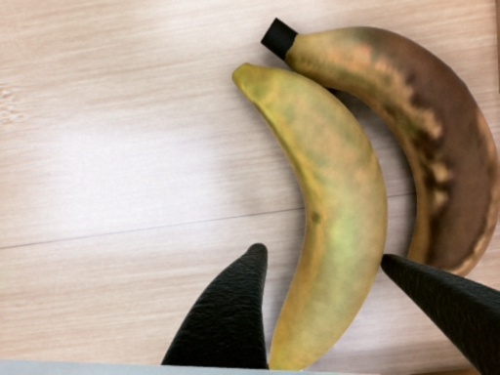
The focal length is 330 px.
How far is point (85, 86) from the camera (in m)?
0.176
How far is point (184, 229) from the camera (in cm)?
18.4
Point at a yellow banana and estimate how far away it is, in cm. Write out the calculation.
Location: (339, 250)
Endpoints: (301, 75), (334, 342)
Apparent size = sqrt((334 - 301)**2 + (342 - 75)**2) = 269 px
Actual size ~ 12.4 cm
Distance = focal length * actual size / apparent size = 330 * 12.4 / 269 = 15.2 cm
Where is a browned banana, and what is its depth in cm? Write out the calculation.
Location: (449, 173)
Endpoints: (339, 28), (488, 246)
Apparent size = sqrt((488 - 339)**2 + (246 - 28)**2) = 264 px
Actual size ~ 11.7 cm
Distance = focal length * actual size / apparent size = 330 * 11.7 / 264 = 14.6 cm
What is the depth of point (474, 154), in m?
0.138
